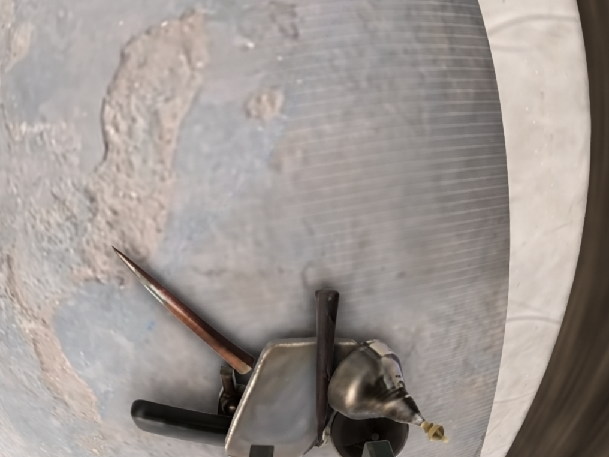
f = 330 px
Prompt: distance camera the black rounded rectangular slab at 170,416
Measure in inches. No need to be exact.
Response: 7 inches

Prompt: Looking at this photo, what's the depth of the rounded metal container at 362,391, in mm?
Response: 163 millimeters

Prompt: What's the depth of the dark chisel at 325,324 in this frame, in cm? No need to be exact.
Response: 17 centimeters

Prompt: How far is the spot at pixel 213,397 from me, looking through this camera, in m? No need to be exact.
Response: 0.20 meters

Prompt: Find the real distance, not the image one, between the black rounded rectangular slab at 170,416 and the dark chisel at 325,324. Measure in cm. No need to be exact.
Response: 11 centimeters

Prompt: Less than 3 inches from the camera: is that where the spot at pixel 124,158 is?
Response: no

